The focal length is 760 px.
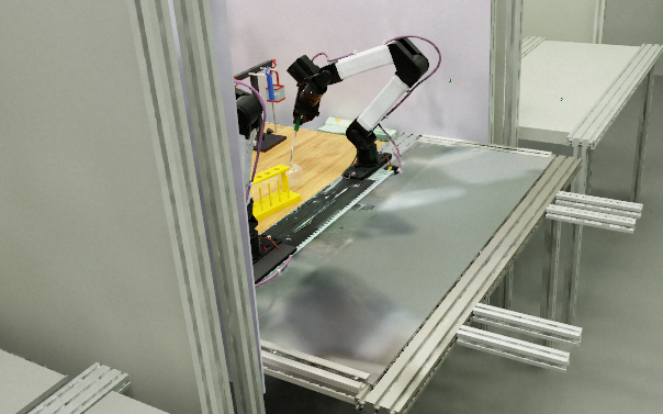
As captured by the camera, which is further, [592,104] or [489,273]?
[592,104]

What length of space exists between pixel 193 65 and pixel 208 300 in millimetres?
380

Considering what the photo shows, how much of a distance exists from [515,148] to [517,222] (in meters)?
0.460

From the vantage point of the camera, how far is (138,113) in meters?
1.170

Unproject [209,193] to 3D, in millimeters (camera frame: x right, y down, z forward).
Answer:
(-208, -22, 1299)

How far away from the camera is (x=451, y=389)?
2530 millimetres

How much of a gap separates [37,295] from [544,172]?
1.432 meters

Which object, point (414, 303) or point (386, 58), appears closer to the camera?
point (414, 303)

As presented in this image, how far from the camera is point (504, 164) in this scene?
227.3 cm

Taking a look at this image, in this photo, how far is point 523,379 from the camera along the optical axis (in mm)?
2549

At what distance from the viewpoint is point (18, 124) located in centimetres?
134.2

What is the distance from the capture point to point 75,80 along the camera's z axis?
3.987 ft

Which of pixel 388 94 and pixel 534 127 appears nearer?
pixel 388 94

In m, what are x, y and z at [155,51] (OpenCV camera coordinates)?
(-0.241, -0.213, 1.043)

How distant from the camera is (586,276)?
3093 mm

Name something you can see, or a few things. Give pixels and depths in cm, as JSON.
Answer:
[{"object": "dark grey stand", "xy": [244, 75], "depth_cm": 241.2}, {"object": "yellow test tube rack", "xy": [274, 201], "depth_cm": 211.2}, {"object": "light green cloth", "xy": [337, 123], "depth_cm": 265.2}]

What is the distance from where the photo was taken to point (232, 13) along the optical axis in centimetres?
273.9

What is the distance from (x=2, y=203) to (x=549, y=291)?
169.8 cm
